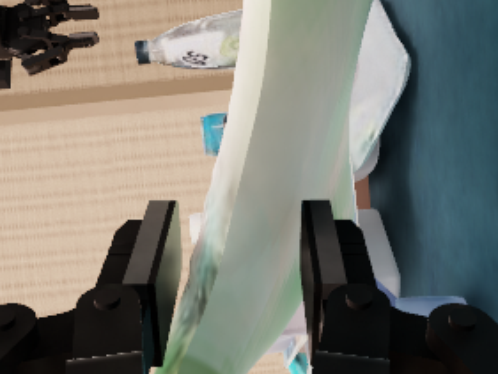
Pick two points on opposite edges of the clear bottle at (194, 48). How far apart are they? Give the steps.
True size: about 5.4 cm
Endpoints: (194, 21), (194, 68)
Size in pixels = 68 - 21 = 47 px
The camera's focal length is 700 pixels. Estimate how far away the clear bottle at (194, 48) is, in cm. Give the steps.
Distance from the camera = focal length * true size / size in pixels = 700 * 5.4 / 47 = 80.4 cm
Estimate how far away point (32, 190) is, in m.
1.973
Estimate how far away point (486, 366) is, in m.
0.119
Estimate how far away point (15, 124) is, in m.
1.983
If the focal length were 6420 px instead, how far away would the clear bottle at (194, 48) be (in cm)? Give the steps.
Distance from the camera = focal length * true size / size in pixels = 6420 * 5.4 / 47 = 737.6 cm
